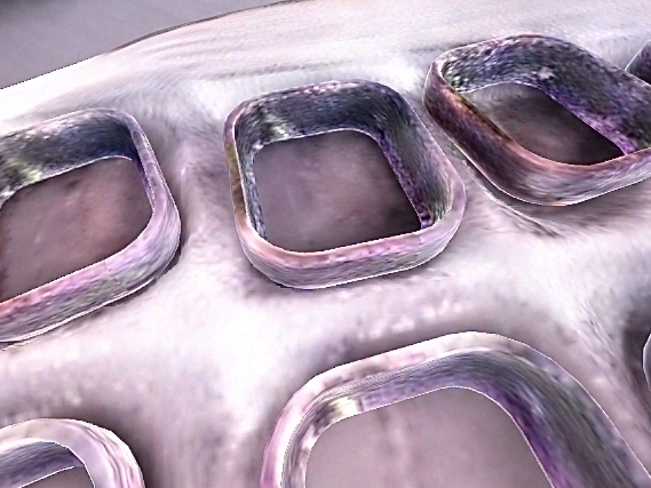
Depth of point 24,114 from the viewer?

79 millimetres.

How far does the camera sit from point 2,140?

68 millimetres.

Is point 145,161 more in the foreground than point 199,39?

Yes.

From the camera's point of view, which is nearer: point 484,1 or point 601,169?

Point 601,169.

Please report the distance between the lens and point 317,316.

56 millimetres.

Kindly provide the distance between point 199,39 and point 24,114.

52 millimetres.

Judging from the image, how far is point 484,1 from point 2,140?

144 millimetres.

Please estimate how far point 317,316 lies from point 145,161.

46 millimetres.

